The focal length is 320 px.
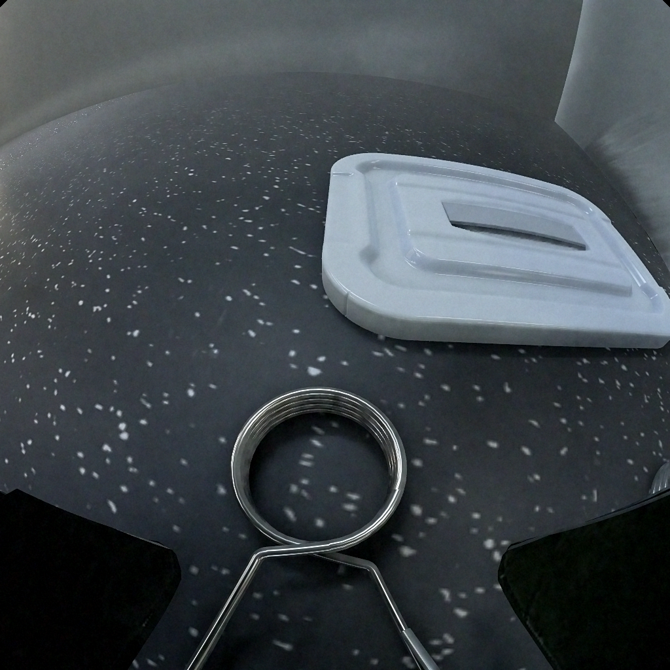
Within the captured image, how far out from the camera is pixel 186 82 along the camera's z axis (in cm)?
88.0

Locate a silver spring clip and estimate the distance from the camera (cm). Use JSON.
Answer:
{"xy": [273, 409], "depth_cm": 11.1}

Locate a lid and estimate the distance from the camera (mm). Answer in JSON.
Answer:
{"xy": [544, 262], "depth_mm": 171}

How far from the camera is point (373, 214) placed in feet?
0.656

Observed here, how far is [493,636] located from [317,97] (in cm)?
69.8

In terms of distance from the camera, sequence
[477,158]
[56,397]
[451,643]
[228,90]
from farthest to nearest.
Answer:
[228,90]
[477,158]
[56,397]
[451,643]

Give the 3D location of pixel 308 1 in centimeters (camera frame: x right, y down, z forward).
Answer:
(-8.0, -101.1, 60.2)

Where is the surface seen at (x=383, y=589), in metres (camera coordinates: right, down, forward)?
(0.016, 0.083, 0.082)

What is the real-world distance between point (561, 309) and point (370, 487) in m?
0.135

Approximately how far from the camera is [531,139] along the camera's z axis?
427mm

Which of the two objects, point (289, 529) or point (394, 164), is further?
point (394, 164)

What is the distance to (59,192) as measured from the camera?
0.289 metres

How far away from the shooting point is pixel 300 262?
0.183m

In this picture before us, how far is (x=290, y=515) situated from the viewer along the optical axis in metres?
0.102

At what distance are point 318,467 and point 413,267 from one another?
0.375 ft

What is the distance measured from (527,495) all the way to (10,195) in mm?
773

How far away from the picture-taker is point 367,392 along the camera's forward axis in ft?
0.437

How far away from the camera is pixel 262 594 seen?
0.083m

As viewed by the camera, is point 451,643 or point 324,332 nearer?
point 451,643
